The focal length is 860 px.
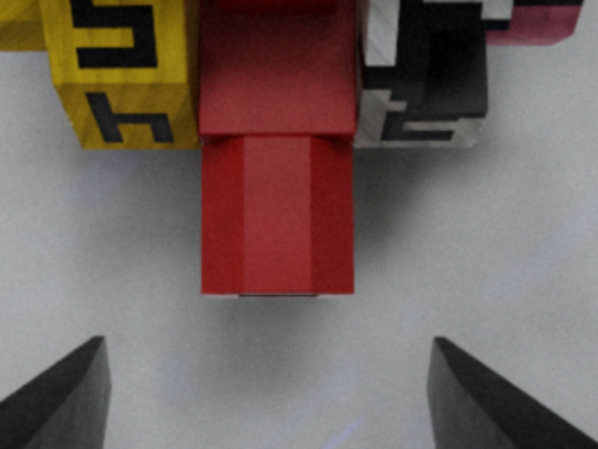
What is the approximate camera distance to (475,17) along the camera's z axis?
122mm

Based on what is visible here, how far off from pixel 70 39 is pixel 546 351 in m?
0.11

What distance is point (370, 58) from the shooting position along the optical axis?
0.408ft

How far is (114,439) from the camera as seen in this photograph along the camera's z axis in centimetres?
17.2

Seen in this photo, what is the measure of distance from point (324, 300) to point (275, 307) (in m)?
0.01

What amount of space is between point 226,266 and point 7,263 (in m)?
0.07

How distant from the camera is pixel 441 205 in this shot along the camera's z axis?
17.9cm

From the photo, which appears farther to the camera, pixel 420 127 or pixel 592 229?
pixel 592 229

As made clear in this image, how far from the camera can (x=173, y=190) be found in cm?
17.8

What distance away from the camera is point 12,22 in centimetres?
13.8

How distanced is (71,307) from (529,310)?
9.3cm

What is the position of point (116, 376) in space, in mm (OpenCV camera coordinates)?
(-37, 31, 173)

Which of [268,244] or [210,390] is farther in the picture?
[210,390]

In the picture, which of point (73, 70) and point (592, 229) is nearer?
point (73, 70)

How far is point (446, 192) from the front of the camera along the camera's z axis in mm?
179

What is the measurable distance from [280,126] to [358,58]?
0.02 meters

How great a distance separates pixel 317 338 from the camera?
175 mm

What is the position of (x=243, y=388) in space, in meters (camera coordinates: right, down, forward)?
(-0.011, 0.033, 0.174)

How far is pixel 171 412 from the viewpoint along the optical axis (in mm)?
173

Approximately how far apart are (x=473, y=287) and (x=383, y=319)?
0.77 inches

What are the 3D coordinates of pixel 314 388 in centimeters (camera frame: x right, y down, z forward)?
(0.3, 3.3, 17.4)
